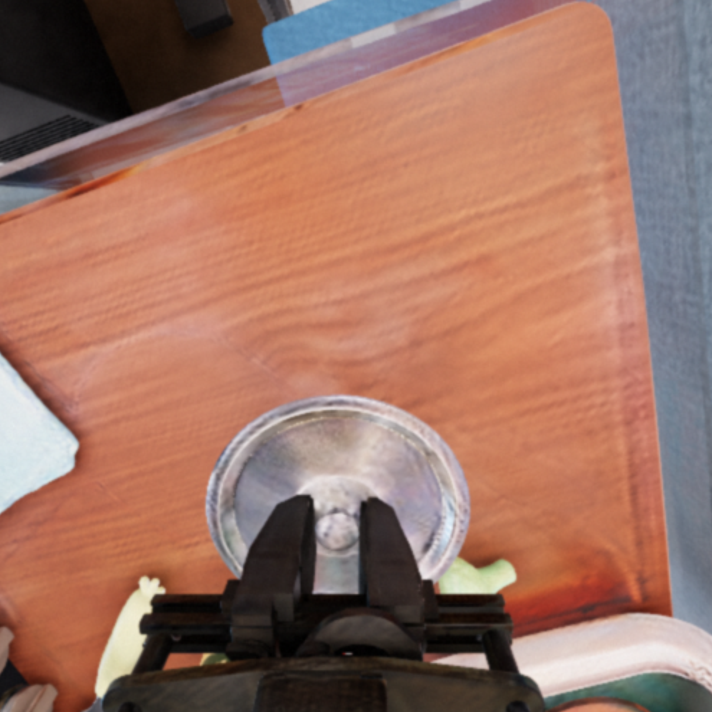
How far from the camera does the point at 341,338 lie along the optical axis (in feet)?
0.658

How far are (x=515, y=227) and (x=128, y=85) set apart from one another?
0.670 meters

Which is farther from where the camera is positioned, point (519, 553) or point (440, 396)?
point (519, 553)

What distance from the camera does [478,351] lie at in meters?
0.203

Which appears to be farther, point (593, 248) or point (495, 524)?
point (495, 524)

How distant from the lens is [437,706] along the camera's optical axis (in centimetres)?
10.1

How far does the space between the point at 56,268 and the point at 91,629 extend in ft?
0.689

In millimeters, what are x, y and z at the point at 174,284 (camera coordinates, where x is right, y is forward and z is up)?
(-80, 193, 32)

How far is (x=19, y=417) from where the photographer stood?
0.665 feet

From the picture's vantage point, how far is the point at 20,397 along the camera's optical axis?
0.658 feet

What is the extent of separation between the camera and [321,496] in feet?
0.530

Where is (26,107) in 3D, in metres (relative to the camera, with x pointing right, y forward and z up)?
(-0.333, 0.445, 0.252)

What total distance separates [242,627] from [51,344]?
0.161 meters

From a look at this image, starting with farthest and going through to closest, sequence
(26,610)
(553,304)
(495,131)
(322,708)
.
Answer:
(26,610)
(553,304)
(495,131)
(322,708)

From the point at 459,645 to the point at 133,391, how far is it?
6.81 inches

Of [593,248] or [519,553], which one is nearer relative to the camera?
[593,248]

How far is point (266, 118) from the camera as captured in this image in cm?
17.4

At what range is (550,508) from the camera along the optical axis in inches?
9.04

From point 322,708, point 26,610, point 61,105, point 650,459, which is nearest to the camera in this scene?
point 322,708

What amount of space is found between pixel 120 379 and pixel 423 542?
6.11 inches

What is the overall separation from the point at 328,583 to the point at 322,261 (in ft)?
0.439

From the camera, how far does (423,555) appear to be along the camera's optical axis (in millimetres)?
174

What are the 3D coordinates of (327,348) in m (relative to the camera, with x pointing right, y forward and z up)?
(-0.013, 0.202, 0.003)
